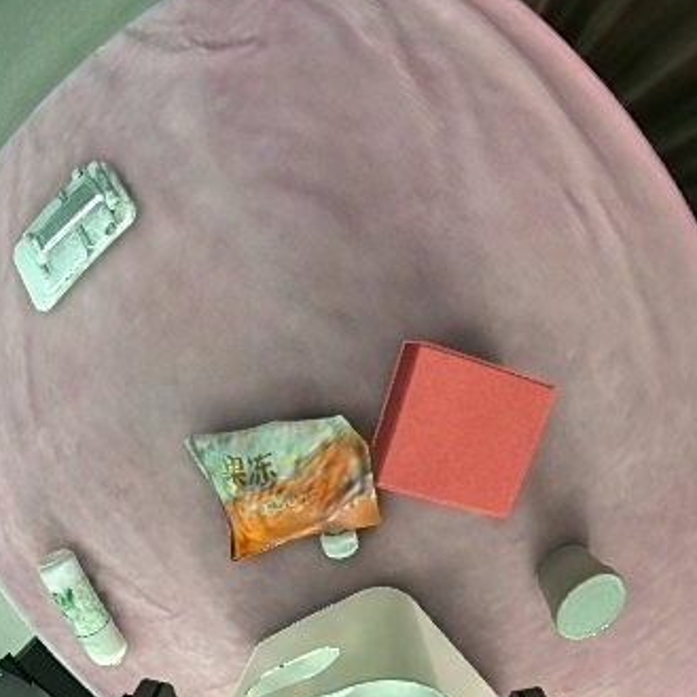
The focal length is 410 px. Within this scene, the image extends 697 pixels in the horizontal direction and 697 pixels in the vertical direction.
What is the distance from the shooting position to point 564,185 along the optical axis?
24.2 centimetres

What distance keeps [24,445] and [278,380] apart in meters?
0.24

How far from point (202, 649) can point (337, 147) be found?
1.298 ft

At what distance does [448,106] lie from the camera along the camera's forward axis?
0.24 metres

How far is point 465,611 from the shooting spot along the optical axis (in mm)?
250

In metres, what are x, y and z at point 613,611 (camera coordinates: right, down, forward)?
(0.183, 0.171, 0.195)

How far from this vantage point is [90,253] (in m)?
0.25

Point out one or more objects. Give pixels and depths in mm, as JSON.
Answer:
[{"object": "orange pouch", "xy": [318, 467], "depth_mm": 224}, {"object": "red block", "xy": [481, 465], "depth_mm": 177}, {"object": "white plastic holder", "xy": [87, 219], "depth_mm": 243}]

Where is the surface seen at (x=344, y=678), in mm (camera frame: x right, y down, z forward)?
(-3, 159, 153)

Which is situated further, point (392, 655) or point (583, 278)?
point (583, 278)

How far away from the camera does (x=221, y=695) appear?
0.26 metres

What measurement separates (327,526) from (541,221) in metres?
0.24

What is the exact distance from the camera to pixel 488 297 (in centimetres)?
24.6

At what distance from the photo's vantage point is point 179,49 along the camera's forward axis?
0.823 feet

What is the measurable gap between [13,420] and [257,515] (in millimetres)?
239

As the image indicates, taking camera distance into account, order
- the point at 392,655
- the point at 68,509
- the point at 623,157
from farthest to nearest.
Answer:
the point at 68,509 → the point at 623,157 → the point at 392,655

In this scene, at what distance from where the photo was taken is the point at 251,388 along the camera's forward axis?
25.3 centimetres

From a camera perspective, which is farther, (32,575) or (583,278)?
(32,575)
